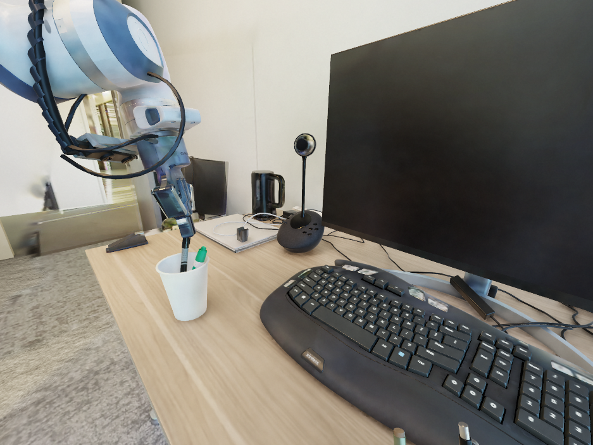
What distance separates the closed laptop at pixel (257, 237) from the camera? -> Roughly 796 millimetres.
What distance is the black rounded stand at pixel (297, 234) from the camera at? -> The black rounded stand at pixel (297, 234) sits about 710 millimetres away.
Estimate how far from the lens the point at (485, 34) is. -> Roughly 372 millimetres from the viewpoint.
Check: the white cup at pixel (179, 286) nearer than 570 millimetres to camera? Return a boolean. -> True
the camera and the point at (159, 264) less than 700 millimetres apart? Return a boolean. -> True
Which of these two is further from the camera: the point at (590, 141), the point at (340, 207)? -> That's the point at (340, 207).
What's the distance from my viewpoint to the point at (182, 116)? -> It's about 322 millimetres away.
